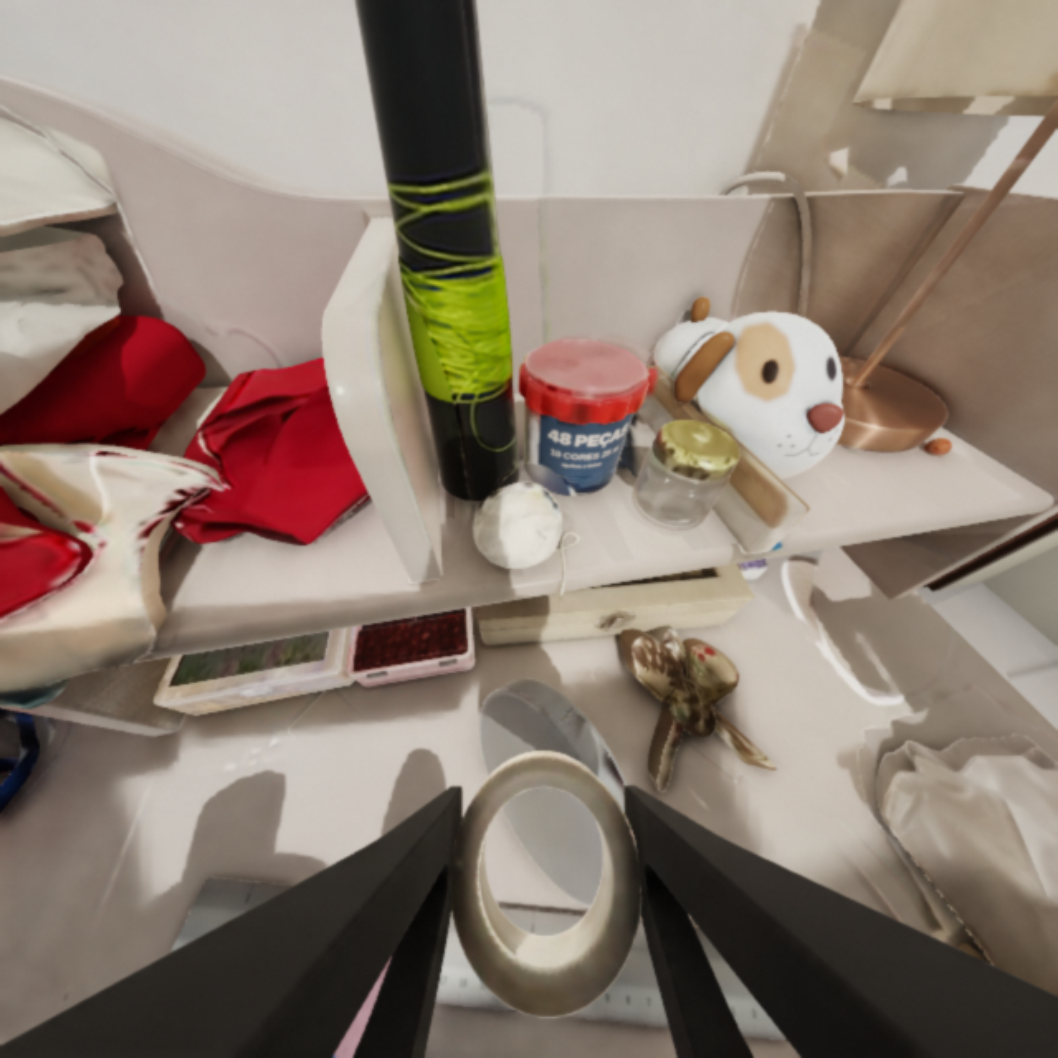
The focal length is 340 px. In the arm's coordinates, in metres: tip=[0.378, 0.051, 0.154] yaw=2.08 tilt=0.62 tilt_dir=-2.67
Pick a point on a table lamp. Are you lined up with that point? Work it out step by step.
Table lamp: at (959, 78)
Where the gripper would land if it went straight down: (528, 808)
Gap right in the image ≈ 0.160 m
Gap up in the image ≈ 0.221 m
Image right, in the arm's axes = (cos(yaw), sin(yaw)) = (cos(2.08), sin(2.08)) = (-0.487, 0.873)
Image up, in the arm's axes = (-sin(yaw), cos(yaw)) = (-0.873, -0.487)
Move = gap right * image right + gap up * image up = 0.160 * (-0.487, 0.873) + 0.221 * (-0.873, -0.487) = (-0.271, 0.032) m
Goal = tip + move = (0.378, 0.051) + (-0.271, 0.032) = (0.107, 0.083) m
Length of the move = sqrt((-0.271)^2 + 0.032^2) = 0.273 m
Lined up (within 0.02 m)? 0.273 >= 0.02, so no
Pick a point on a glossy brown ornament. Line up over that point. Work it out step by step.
Glossy brown ornament: at (700, 663)
Where the gripper would land if it went straight down: (528, 808)
Gap right in the image ≈ 0.131 m
Gap up in the image ≈ 0.086 m
Image right, in the arm's axes = (cos(yaw), sin(yaw)) = (cos(2.08), sin(2.08)) = (-0.487, 0.873)
Image up, in the arm's axes = (-sin(yaw), cos(yaw)) = (-0.873, -0.487)
Move = gap right * image right + gap up * image up = 0.131 * (-0.487, 0.873) + 0.086 * (-0.873, -0.487) = (-0.139, 0.072) m
Goal = tip + move = (0.378, 0.051) + (-0.139, 0.072) = (0.239, 0.123) m
Length of the move = sqrt((-0.139)^2 + 0.072^2) = 0.157 m
Lined up before the move (within 0.02 m)? 0.157 >= 0.02, so no
